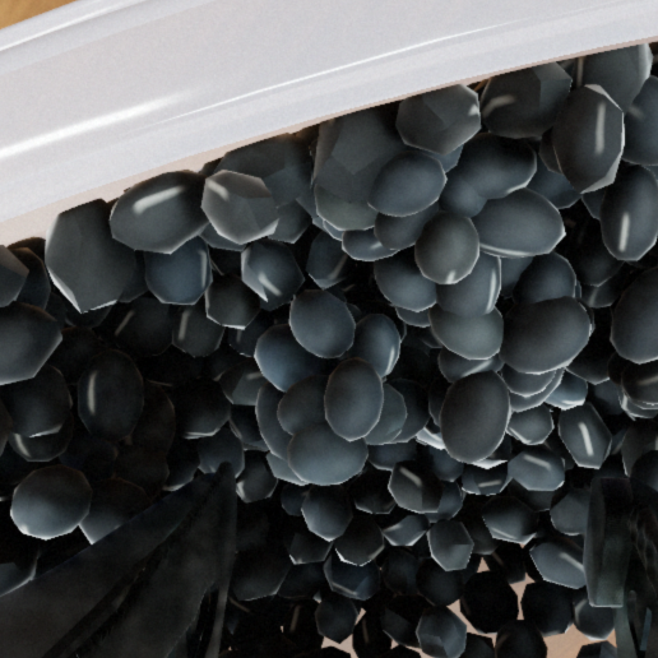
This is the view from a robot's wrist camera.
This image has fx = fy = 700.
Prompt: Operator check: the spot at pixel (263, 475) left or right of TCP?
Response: Left, as far as I can tell.

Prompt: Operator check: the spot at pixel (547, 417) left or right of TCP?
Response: Right, as far as I can tell.

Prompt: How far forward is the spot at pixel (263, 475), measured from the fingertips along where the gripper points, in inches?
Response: Around 0.6 inches forward.

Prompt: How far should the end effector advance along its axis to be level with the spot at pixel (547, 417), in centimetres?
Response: Roughly 1.7 centimetres.

